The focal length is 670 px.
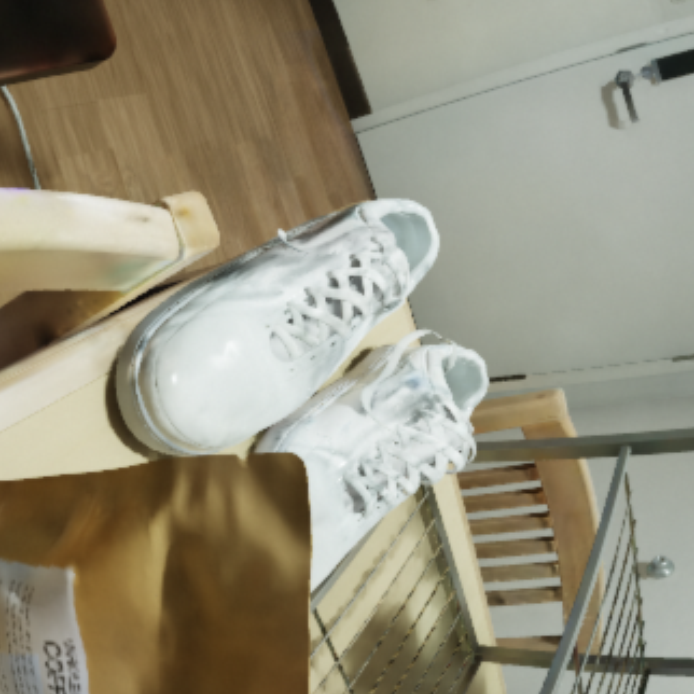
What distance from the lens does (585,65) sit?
1.726 meters

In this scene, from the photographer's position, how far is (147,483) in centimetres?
19.4

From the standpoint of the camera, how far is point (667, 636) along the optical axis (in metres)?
1.093

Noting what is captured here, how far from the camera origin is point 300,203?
1.859 m

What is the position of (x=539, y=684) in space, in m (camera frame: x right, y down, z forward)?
(0.366, 0.614, 1.101)

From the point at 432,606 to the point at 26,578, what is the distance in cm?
55.6

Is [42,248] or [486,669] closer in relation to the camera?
[42,248]

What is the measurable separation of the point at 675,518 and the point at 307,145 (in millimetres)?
1420

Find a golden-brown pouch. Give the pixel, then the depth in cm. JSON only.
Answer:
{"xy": [190, 617], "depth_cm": 18.4}

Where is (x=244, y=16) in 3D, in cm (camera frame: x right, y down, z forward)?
(-27.4, -94.1, 174.2)

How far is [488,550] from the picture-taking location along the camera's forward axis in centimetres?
95.6

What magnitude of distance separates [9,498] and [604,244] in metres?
1.931

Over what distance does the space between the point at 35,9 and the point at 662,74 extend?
1716 millimetres

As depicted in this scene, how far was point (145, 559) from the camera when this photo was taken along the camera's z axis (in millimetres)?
185

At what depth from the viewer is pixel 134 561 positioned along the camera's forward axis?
0.185m

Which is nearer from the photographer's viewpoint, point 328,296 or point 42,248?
point 42,248

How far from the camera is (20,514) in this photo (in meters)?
0.227
